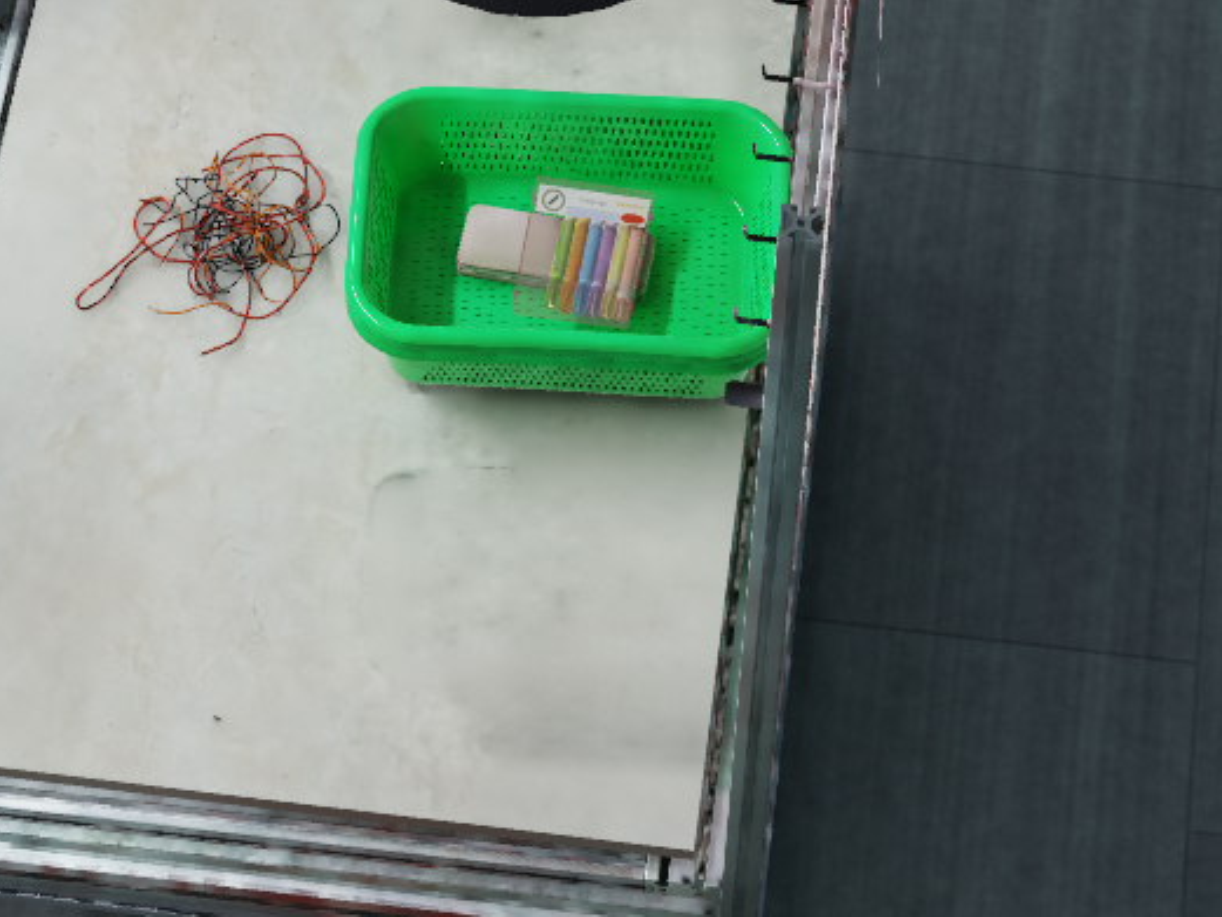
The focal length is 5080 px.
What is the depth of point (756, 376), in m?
4.43
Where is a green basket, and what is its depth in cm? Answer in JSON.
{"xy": [718, 376], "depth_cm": 432.9}
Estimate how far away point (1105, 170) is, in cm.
548.2
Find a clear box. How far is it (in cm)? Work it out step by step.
Position in the image: (587, 219)
Opposite edges: (523, 241), (642, 264)
Size in pixels = sqrt((642 - 523)^2 + (264 - 241)^2) = 121 px
True size: about 10.5 cm
Depth = focal length * true size / size in pixels = 5080 * 10.5 / 121 = 440.8 cm
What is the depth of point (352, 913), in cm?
416.0
